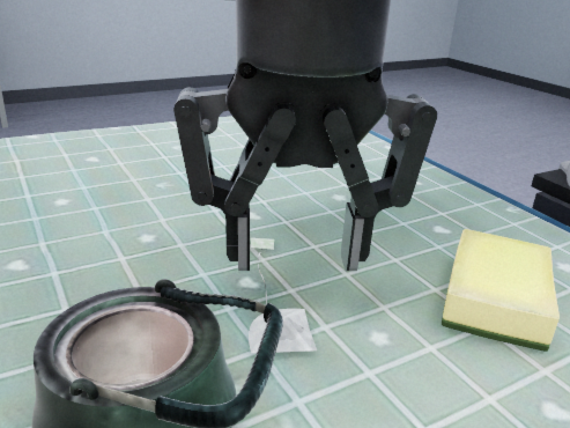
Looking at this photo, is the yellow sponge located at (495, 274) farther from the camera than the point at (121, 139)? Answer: no
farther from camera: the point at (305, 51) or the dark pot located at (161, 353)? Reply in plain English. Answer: The dark pot located at (161, 353) is the farther one.
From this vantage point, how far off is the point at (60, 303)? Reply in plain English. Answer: It's roughly 14.3 inches from the lens.
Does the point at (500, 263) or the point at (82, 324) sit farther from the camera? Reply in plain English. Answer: The point at (500, 263).
